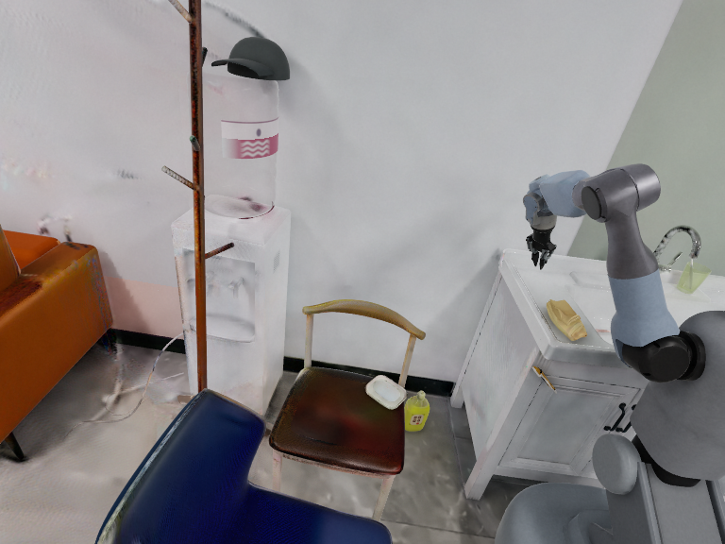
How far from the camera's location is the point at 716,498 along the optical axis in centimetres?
99.2

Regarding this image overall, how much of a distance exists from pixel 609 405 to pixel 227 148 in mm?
1387

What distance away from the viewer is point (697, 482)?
39.24 inches

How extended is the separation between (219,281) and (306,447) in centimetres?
64.8

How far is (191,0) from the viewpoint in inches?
35.04

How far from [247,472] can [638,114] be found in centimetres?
165.8

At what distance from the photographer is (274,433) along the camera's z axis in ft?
3.935

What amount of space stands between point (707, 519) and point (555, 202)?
0.828m

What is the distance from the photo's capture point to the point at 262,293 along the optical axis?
1379 mm

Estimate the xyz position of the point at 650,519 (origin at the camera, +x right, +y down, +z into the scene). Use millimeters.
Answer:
(666, 572, 954)

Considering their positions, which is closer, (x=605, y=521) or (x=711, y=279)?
(x=605, y=521)

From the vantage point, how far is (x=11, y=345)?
1318 mm

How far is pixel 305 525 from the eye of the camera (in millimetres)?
999

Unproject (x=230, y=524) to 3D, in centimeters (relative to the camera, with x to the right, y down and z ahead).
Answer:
(-29.5, 56.6, 92.7)

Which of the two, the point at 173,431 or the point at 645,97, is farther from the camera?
the point at 645,97

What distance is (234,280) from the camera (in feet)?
4.529

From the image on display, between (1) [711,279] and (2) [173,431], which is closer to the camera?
(2) [173,431]

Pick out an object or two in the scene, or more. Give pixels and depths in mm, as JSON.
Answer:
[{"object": "wooden chair", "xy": [373, 439], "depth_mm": 1224}, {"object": "cabinet", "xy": [555, 421], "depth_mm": 1334}, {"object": "dark cap", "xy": [251, 52], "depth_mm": 1125}, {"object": "wooden coat stand", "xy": [197, 82], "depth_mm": 973}, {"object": "yellow-green plastic bottle", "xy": [413, 414], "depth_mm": 1718}, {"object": "yellow folded cloth", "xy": [555, 308], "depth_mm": 1262}]
